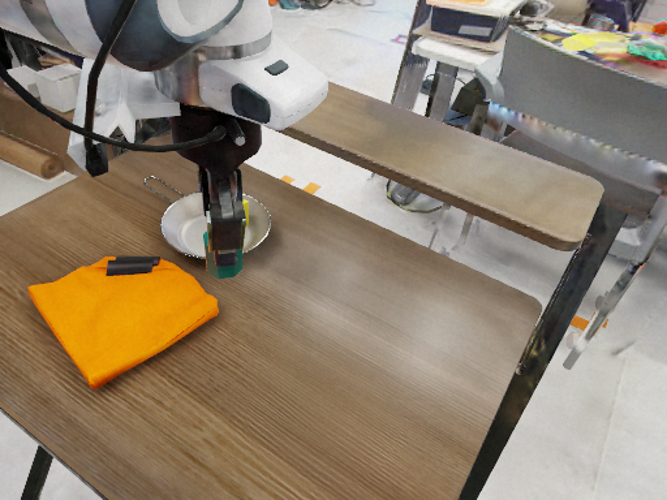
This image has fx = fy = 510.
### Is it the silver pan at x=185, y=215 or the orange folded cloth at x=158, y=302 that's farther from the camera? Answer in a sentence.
The silver pan is the farther one.

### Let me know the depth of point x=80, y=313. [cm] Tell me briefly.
Roughly 53.2 cm.

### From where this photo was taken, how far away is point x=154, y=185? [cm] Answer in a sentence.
It's about 73.0 cm away.

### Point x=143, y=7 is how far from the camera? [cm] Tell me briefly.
Approximately 24.4 cm.

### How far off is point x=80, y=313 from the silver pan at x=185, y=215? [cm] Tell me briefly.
roughly 19.3 cm

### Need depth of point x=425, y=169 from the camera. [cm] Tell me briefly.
58.5 cm or so.

